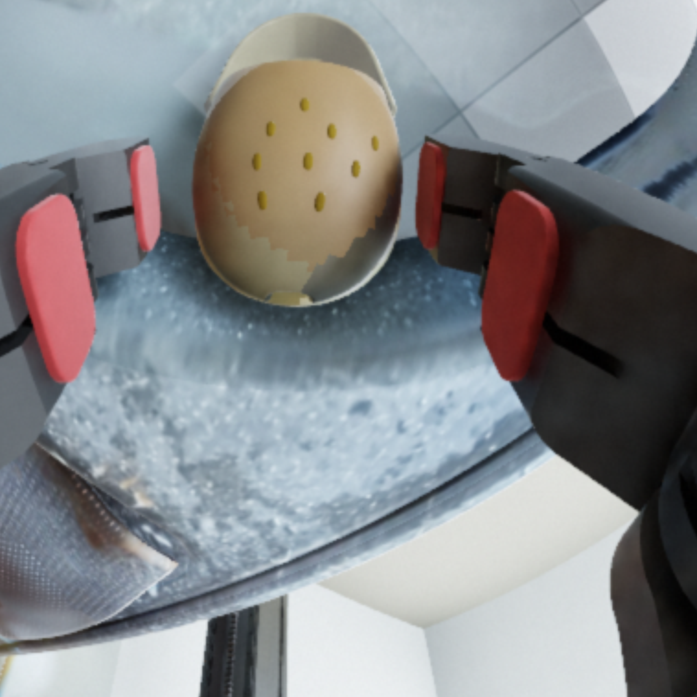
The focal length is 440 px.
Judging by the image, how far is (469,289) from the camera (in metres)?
0.170

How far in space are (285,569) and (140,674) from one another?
1224 mm

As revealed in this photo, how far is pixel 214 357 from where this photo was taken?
0.497ft

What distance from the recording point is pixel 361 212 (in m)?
0.140

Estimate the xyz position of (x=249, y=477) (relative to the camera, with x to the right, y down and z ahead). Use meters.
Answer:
(-0.041, 0.056, 0.183)

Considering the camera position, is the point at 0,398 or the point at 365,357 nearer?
the point at 0,398

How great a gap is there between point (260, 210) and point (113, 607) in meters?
0.285

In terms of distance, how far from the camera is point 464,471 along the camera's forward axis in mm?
196

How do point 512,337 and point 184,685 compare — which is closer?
point 512,337

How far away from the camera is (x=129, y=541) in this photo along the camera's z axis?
212 mm

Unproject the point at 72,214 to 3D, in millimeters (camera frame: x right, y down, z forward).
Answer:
(-55, -27, 74)

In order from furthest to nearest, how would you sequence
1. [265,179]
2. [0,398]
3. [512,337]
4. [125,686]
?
[125,686] → [265,179] → [512,337] → [0,398]

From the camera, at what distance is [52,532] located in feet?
0.725

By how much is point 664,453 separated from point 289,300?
128mm

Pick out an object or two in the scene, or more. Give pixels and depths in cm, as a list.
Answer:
- clog (260, 192): 13.1 cm

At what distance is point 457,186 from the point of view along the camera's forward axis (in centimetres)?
12.4

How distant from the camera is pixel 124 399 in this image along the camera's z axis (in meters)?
0.154
